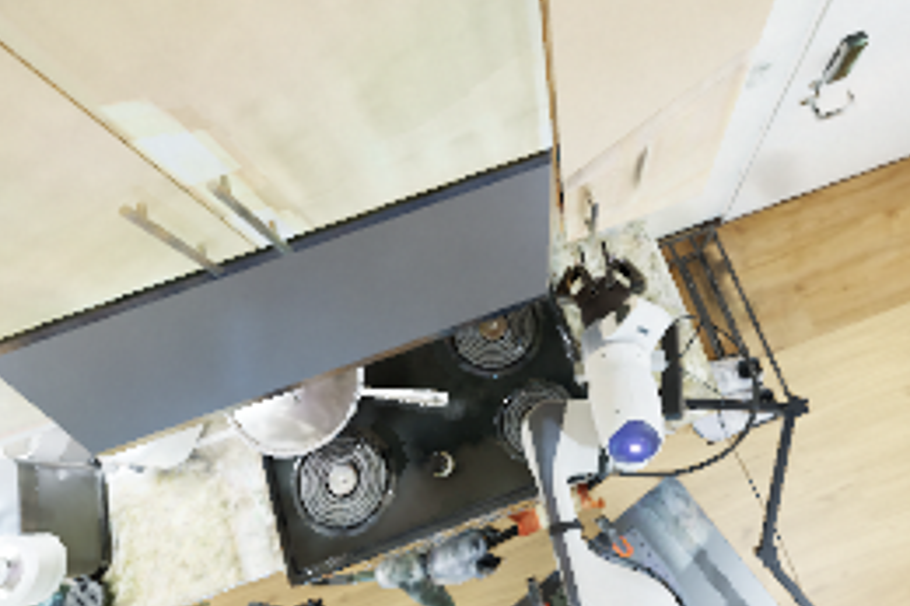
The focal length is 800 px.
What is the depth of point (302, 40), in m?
0.648
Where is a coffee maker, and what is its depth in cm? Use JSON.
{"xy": [26, 562], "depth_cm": 151.9}
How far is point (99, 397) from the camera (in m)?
1.025
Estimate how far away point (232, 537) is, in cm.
179.8
